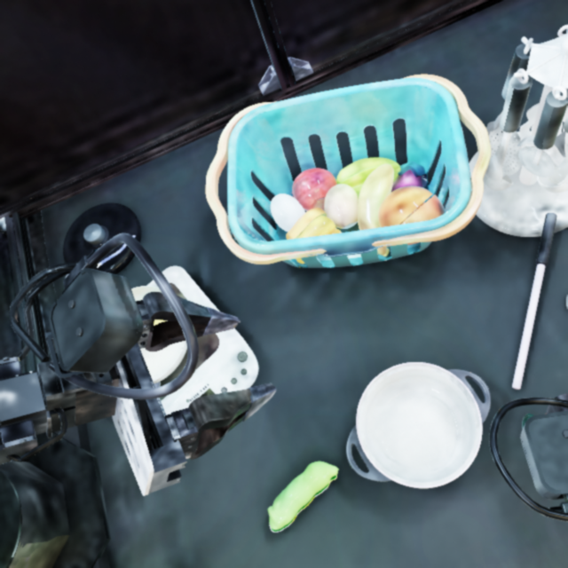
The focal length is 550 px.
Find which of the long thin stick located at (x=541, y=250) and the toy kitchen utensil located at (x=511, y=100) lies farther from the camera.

The long thin stick, I'd say.

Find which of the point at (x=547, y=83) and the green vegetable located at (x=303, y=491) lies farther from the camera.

The green vegetable located at (x=303, y=491), I'd say.

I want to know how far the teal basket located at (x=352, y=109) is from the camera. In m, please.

That's 0.603 m.

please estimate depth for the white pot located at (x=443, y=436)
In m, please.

Its depth is about 0.557 m.

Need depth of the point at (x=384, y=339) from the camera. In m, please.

Roughly 0.610 m from the viewpoint.

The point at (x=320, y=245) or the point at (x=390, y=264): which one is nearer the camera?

The point at (x=320, y=245), by the look of it.

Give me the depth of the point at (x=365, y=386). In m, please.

It's roughly 0.596 m from the lens.

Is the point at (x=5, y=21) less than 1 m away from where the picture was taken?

yes

